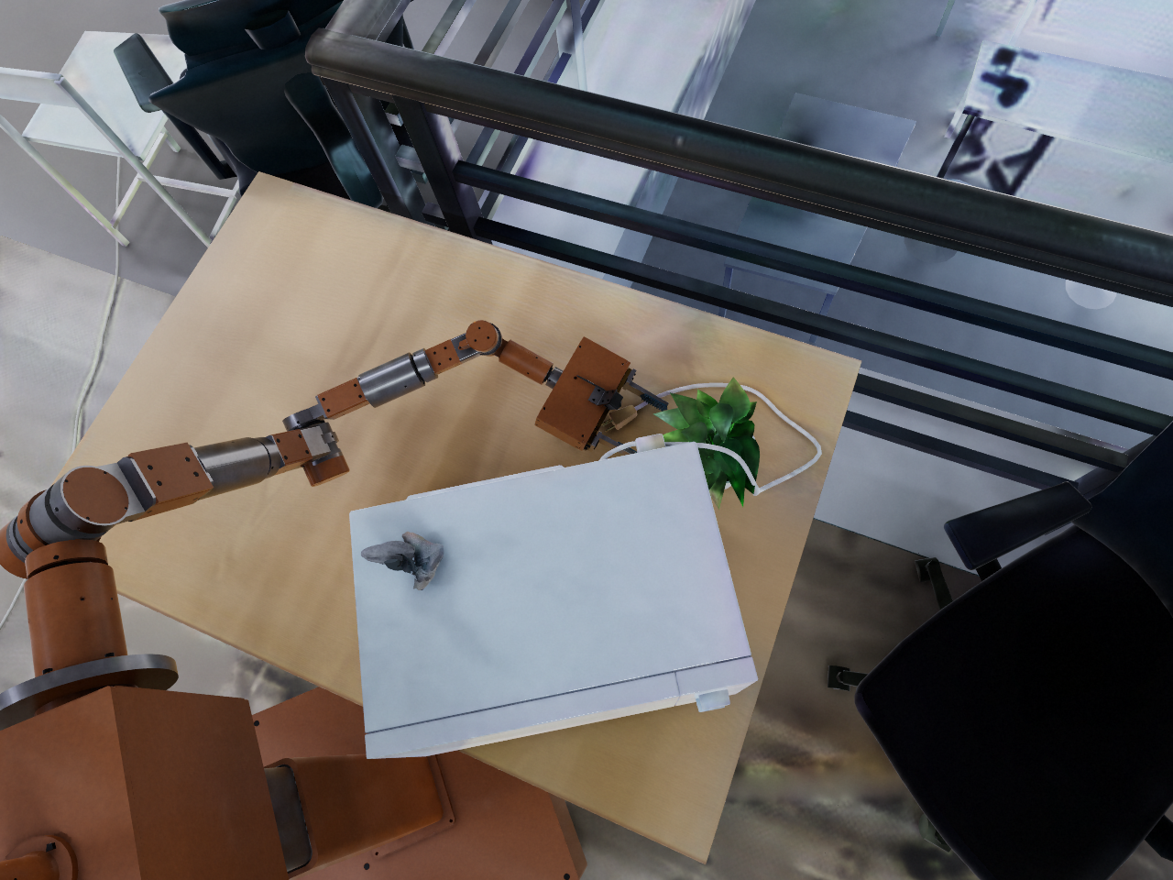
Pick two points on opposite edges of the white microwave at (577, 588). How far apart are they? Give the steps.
Physical size ≈ 46.0 cm
Edges: (357, 624), (728, 565)
Size in the image = √((728 − 357)² + (624 − 565)²) = 376 px
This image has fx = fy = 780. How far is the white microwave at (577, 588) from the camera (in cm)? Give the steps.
Depth = focal length × physical size ÷ size in the image = 780 × 46.0 ÷ 376 = 95.4 cm
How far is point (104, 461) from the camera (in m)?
1.361
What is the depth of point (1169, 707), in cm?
136.0
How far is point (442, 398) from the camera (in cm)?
135.1
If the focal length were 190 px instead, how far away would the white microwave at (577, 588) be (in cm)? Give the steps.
Depth = focal length × physical size ÷ size in the image = 190 × 46.0 ÷ 376 = 23.2 cm
